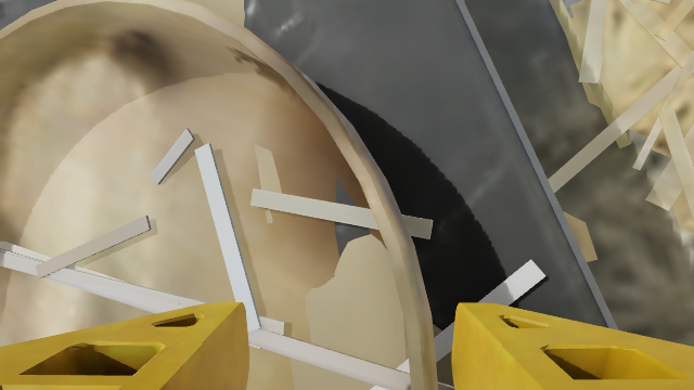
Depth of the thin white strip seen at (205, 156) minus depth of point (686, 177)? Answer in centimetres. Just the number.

-2.0

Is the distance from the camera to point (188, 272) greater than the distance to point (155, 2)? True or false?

true

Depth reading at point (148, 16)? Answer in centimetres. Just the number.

11.8

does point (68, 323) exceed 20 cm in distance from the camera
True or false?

false

